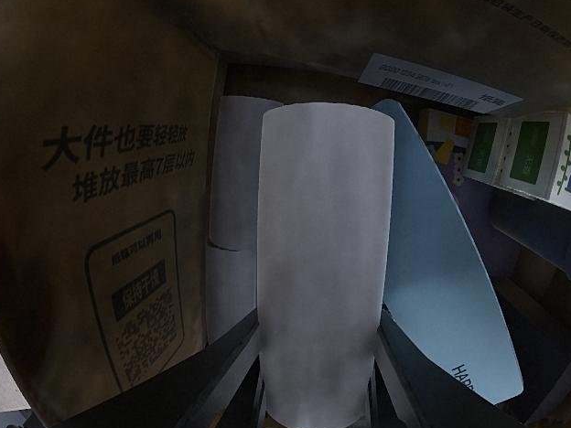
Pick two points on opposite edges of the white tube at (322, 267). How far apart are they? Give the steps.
Physical size ~ 3.5 cm
Edges: (257, 264), (385, 271)
Apparent size = sqrt((385 - 257)**2 + (271 - 264)**2) = 128 px
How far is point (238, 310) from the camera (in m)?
0.197
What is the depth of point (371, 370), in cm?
8.0
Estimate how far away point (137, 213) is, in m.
0.090
